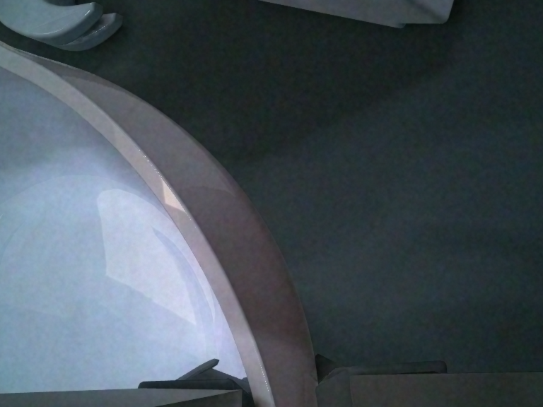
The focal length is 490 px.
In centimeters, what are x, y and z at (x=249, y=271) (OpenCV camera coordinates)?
(-0.3, 0.9, 6.3)

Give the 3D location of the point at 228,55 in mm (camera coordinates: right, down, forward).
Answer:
(-19, -67, 223)

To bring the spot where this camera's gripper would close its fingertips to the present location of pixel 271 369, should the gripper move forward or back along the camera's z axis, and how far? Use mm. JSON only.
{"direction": "back", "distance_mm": 27}

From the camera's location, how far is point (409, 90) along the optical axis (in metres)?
0.20

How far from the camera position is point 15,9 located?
22.8cm

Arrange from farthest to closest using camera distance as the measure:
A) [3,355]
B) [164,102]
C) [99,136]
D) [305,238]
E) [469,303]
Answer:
[164,102], [305,238], [469,303], [3,355], [99,136]

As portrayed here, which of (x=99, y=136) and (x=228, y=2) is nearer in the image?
(x=99, y=136)

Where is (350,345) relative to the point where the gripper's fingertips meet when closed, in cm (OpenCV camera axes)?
(3.0, 3.0, 12.6)

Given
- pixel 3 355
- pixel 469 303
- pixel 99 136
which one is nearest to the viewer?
pixel 99 136

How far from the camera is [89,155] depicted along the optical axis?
0.10 meters

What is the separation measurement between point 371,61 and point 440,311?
0.11 metres

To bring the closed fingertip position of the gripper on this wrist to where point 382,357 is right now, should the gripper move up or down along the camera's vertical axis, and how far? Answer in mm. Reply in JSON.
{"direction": "down", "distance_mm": 34}

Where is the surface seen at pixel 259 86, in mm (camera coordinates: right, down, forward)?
(-5, -52, 219)

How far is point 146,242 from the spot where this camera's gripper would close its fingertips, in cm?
4.1

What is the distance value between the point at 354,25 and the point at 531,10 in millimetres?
67

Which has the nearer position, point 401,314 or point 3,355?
point 3,355

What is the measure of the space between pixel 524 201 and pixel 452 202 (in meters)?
0.03

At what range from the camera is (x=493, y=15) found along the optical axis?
18.2 centimetres

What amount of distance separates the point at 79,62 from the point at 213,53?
7.6 centimetres

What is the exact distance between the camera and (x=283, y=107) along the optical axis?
0.706 feet

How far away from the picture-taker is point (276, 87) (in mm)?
216

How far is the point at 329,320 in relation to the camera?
0.706ft

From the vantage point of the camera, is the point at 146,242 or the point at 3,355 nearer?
the point at 146,242

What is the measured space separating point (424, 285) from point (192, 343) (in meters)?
0.13

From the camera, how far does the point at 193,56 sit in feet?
0.75

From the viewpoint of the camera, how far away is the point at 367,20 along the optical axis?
19.0 centimetres

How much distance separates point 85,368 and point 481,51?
172 mm
